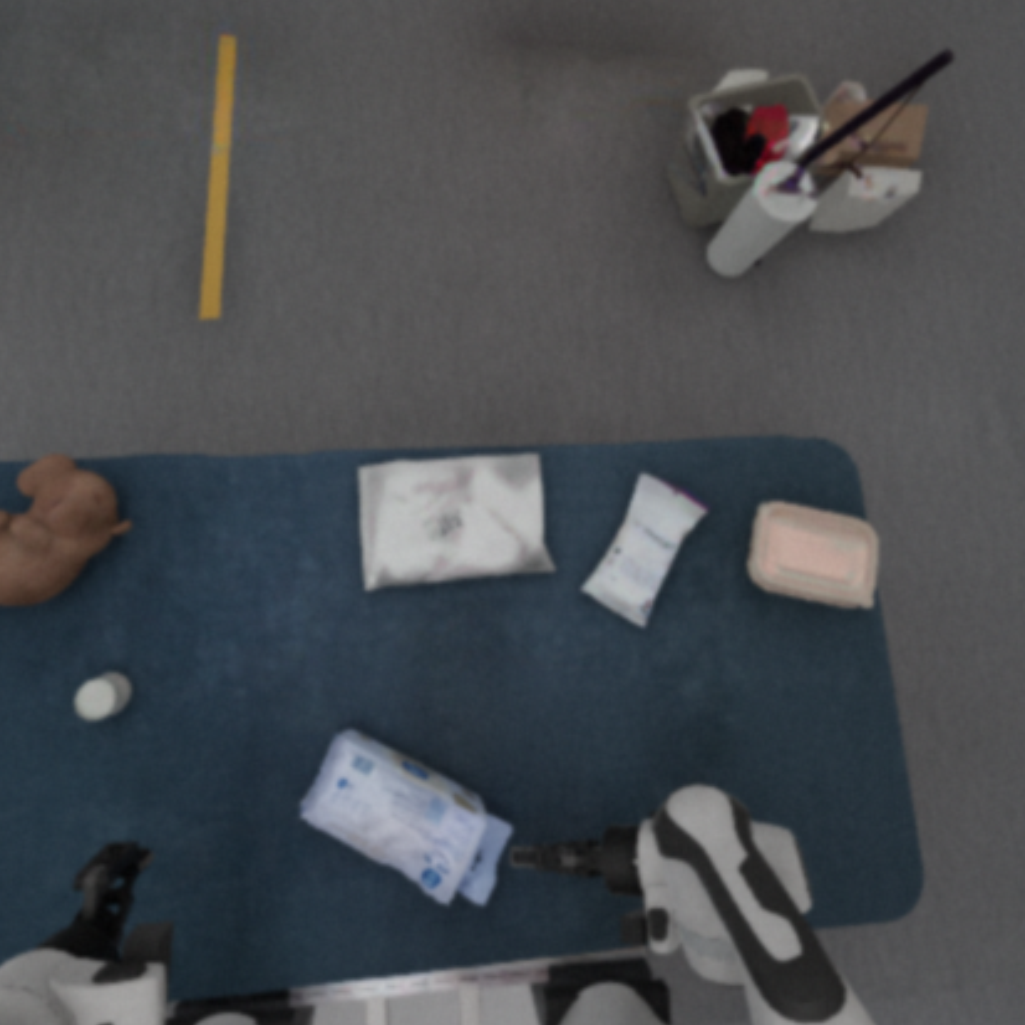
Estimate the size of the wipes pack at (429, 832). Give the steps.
Actual size ≈ 26.9 cm
Opposite edges: (320, 771), (496, 869)
Apparent size = √((496 - 320)² + (869 - 771)²) = 201 px
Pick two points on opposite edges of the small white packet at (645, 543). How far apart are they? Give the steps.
Actual size ≈ 21.5 cm
Opposite edges: (610, 607), (678, 486)
Apparent size = √((678 - 610)² + (607 - 486)²) = 139 px
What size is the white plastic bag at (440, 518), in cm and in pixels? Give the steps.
Actual size ≈ 27.6 cm
Opposite edges: (360, 527), (543, 508)
Apparent size = √((543 - 360)² + (527 - 508)²) = 184 px
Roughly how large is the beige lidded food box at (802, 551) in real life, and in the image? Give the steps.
Actual size ≈ 19.0 cm
Opposite edges: (752, 541), (875, 566)
Apparent size = √((875 - 752)² + (566 - 541)²) = 126 px
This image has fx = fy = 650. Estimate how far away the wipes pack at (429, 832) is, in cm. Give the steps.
Depth = focal length · actual size / apparent size = 650 · 26.9 / 201 = 87.0 cm
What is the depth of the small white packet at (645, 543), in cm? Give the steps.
Depth = focal length · actual size / apparent size = 650 · 21.5 / 139 = 100.5 cm
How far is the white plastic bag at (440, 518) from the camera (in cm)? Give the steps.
Depth = focal length · actual size / apparent size = 650 · 27.6 / 184 = 97.5 cm
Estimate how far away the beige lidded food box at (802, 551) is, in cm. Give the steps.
Depth = focal length · actual size / apparent size = 650 · 19.0 / 126 = 98.0 cm
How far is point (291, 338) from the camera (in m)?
1.782
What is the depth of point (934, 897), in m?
1.679
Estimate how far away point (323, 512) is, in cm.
98.0
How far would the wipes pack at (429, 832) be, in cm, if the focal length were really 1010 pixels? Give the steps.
Depth = focal length · actual size / apparent size = 1010 · 26.9 / 201 = 135.2 cm
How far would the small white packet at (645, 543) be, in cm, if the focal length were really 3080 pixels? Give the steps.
Depth = focal length · actual size / apparent size = 3080 · 21.5 / 139 = 476.4 cm
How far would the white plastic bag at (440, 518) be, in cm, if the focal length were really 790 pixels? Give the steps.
Depth = focal length · actual size / apparent size = 790 · 27.6 / 184 = 118.5 cm
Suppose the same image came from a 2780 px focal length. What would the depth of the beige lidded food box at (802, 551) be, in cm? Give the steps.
Depth = focal length · actual size / apparent size = 2780 · 19.0 / 126 = 419.2 cm
